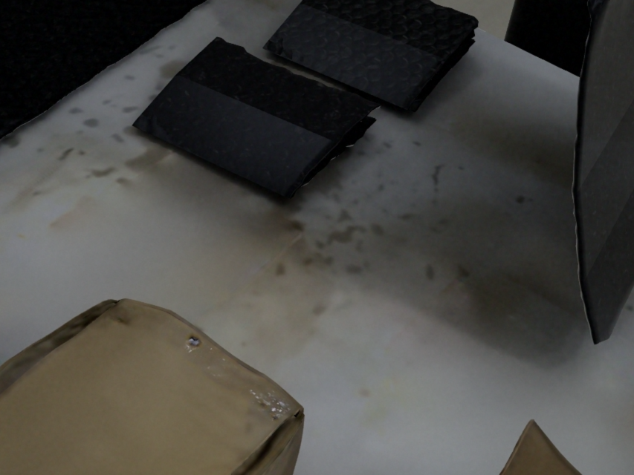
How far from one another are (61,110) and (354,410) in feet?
1.04

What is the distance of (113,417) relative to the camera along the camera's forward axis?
0.44m

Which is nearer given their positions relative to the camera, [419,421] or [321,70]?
[419,421]

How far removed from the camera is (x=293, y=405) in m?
0.46

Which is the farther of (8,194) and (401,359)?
(8,194)

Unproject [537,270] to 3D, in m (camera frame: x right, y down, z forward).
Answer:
(0.143, 0.021, 0.673)

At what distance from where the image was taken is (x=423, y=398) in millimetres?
594

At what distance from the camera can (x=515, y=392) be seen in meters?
0.60

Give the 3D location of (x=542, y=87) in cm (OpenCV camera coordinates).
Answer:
(17.7, -11.8, 81.6)

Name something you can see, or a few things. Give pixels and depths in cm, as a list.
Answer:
- black bubble wrap sheet (242, 133): 71.6 cm

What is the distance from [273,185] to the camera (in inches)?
27.26

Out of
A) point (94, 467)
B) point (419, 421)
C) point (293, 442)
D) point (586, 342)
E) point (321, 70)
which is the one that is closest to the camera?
point (94, 467)

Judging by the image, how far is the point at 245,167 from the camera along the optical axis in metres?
0.70

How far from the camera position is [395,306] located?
0.64 meters

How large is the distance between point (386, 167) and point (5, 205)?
0.26m

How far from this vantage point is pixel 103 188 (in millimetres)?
688

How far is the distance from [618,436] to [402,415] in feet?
0.41

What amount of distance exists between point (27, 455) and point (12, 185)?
294mm
